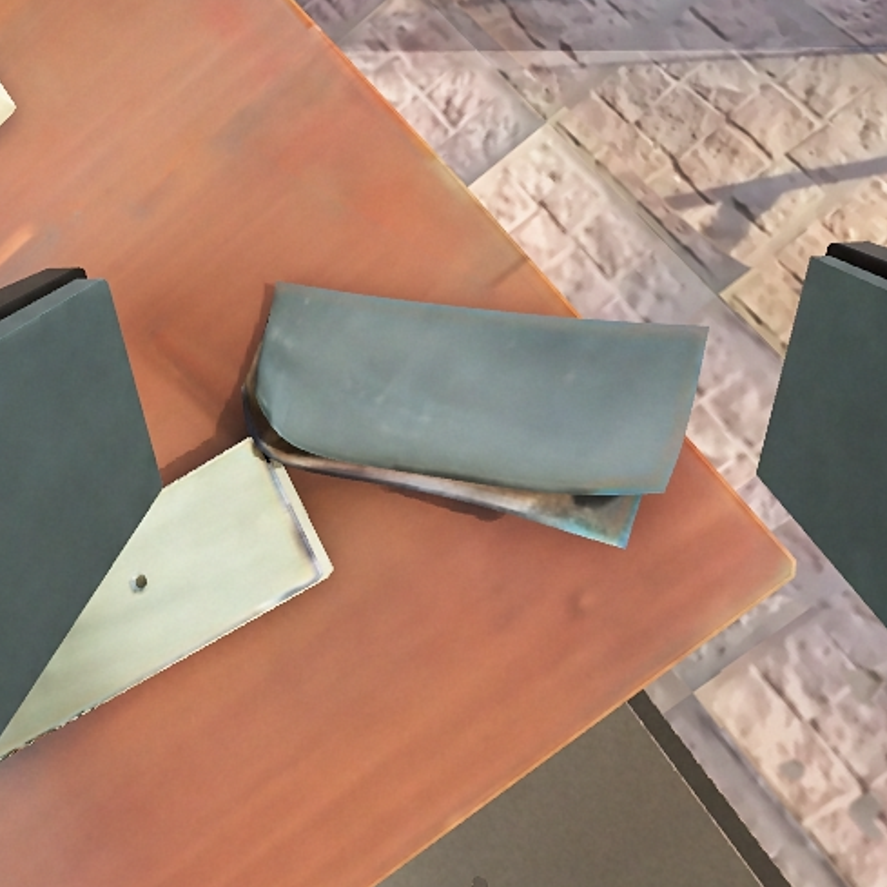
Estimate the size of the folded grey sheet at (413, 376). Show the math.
True span ≈ 12.6 cm
Opposite edges: (259, 339), (683, 442)
Span in the image = √((683 - 259)² + (442 - 339)²) = 436 px
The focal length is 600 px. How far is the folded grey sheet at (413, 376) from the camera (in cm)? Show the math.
Distance from the camera = focal length · true span / span in the image = 600 · 12.6 / 436 = 17.3 cm
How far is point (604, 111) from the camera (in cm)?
97.0
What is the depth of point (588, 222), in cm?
94.8
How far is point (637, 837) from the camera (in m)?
0.440
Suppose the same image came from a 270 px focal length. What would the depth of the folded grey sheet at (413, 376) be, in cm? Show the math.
Distance from the camera = focal length · true span / span in the image = 270 · 12.6 / 436 = 7.8 cm
